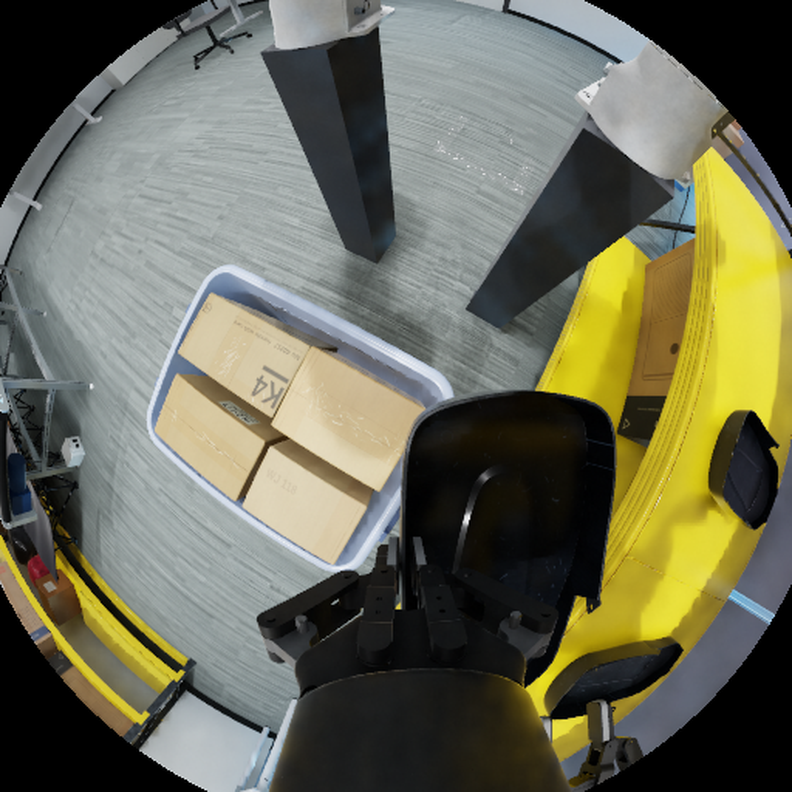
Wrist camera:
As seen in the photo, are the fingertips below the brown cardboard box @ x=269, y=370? Yes
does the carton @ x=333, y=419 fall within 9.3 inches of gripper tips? No
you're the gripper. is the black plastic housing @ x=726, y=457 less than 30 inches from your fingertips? Yes
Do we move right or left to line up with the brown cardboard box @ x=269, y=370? Left
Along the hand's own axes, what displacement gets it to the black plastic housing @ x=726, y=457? 17.1 inches to the right / 0.7 inches up / 1.9 inches forward
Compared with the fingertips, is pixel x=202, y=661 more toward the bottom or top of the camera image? Bottom
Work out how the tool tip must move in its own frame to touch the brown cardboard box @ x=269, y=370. 9.3 inches to the left / 5.5 inches up / 13.7 inches forward
